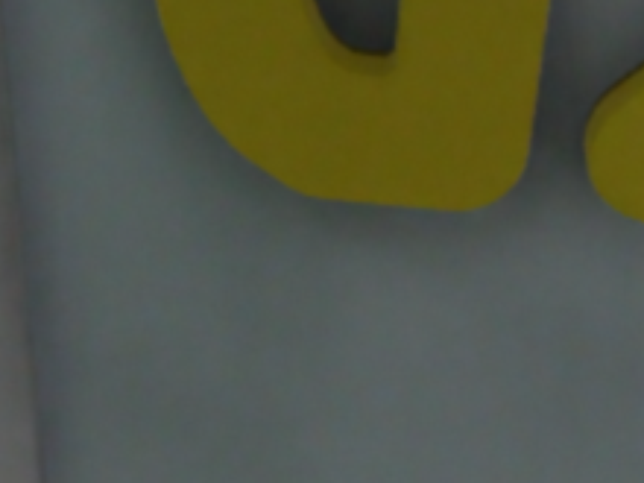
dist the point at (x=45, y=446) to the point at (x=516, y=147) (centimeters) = 4.4
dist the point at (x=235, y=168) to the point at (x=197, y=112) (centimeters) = 0.5
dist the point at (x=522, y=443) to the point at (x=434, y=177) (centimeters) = 2.5
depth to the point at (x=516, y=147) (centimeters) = 11.1
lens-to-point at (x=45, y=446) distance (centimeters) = 13.0
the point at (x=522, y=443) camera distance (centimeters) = 12.6
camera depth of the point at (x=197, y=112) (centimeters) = 11.6
